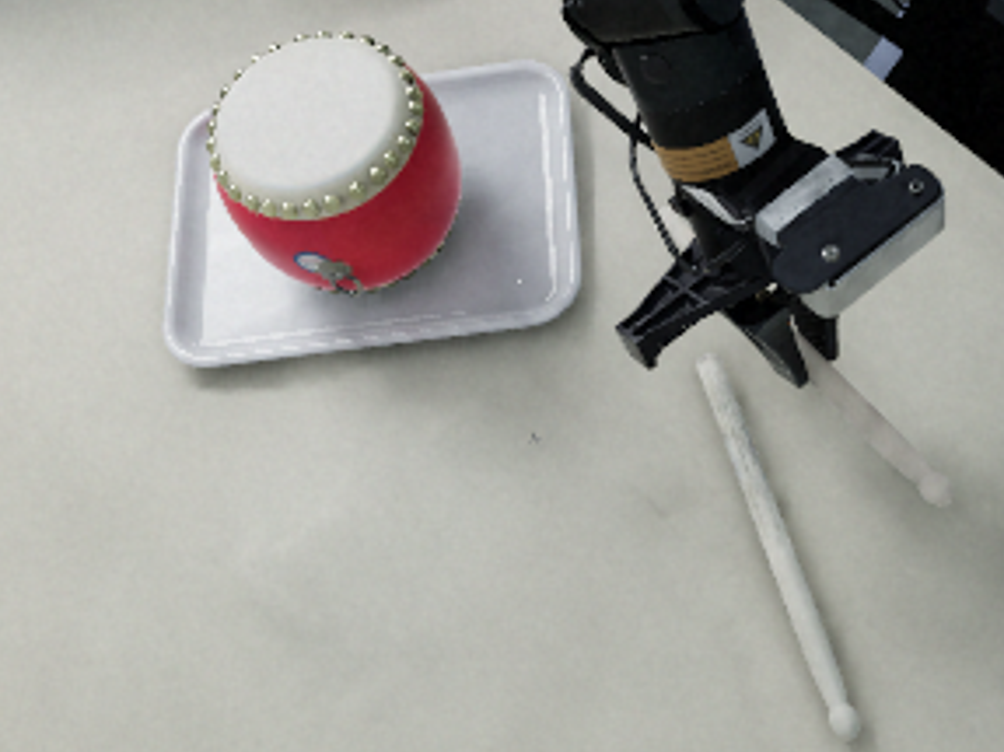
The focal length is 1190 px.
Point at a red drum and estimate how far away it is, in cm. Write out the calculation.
Location: (351, 120)
Edge pixels: (276, 44), (397, 286)
Apparent span = √((397 - 276)² + (286 - 44)²) = 271 px
Actual span ≈ 15.0 cm
Distance = focal length · actual span / apparent span = 1190 · 15.0 / 271 = 65.9 cm
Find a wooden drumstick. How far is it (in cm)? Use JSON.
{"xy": [893, 438], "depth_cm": 59.8}
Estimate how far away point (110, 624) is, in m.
0.676
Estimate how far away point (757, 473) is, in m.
0.650
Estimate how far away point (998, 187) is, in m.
0.715
